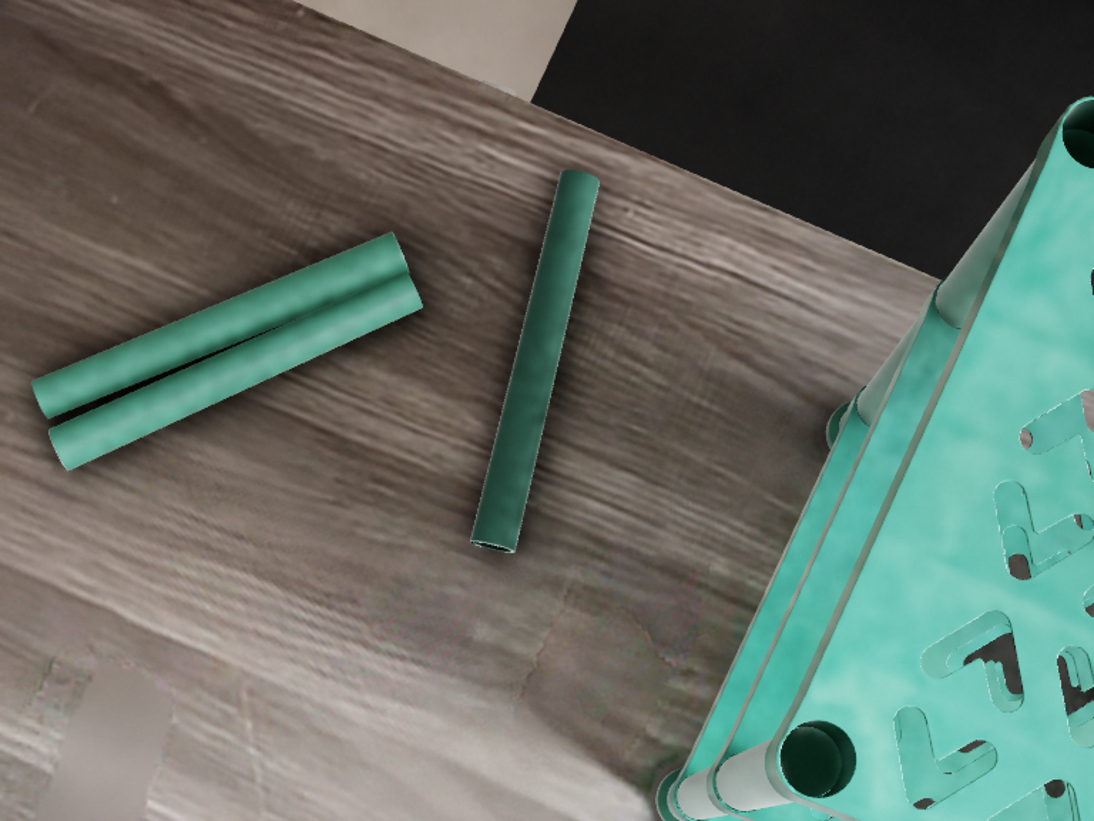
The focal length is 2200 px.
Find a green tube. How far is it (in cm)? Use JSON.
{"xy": [514, 475], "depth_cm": 100.3}
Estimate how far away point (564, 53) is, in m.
1.45
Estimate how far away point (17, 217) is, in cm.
104.4
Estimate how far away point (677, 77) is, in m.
1.45
